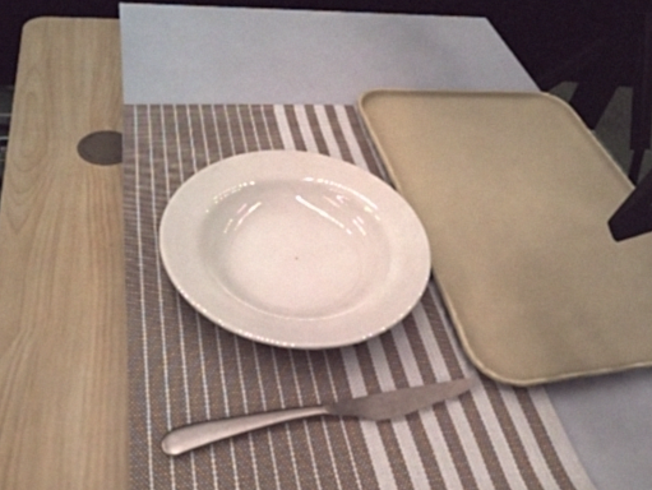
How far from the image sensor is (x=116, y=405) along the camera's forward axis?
44.3 cm

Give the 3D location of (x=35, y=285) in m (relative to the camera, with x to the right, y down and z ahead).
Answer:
(-0.227, 0.032, 0.503)

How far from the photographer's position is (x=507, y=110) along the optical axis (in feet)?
2.406

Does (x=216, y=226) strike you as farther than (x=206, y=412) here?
Yes

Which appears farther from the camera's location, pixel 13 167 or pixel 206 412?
pixel 13 167

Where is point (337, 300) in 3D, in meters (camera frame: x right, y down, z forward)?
(0.009, 0.043, 0.489)

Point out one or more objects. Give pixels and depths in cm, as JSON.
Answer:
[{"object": "white deep plate", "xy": [354, 240], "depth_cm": 53.7}, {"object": "silver table knife", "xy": [250, 421], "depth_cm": 41.3}, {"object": "beige tray", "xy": [525, 222], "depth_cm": 59.9}]

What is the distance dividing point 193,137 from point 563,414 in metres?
0.413

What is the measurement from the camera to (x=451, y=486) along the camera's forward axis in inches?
16.03

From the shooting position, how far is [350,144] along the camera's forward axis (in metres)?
0.645

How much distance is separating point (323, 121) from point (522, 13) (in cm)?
159.6

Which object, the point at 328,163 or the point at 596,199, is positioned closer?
the point at 328,163

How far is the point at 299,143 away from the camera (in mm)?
634

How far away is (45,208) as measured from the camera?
560mm

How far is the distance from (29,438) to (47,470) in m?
0.027

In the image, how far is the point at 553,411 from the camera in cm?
45.8

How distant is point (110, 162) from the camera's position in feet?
2.001

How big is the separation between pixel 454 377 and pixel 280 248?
17.3 cm
